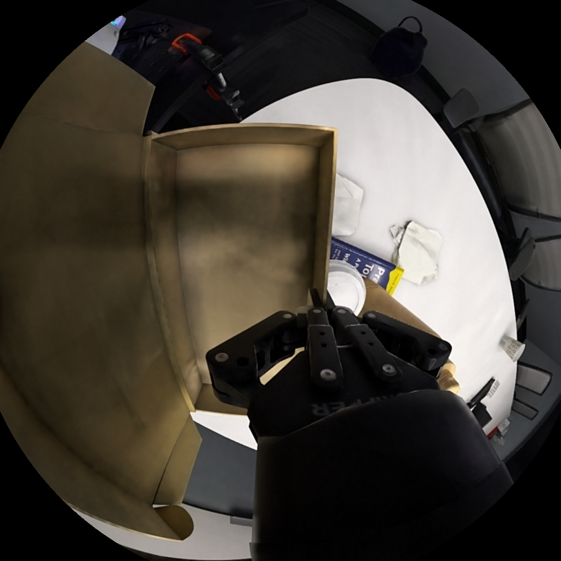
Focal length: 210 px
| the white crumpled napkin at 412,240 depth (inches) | 15.0 |
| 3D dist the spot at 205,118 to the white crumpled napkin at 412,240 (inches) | 45.6 |
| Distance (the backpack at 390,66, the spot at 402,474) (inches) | 59.4 |
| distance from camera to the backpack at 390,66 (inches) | 25.1 |
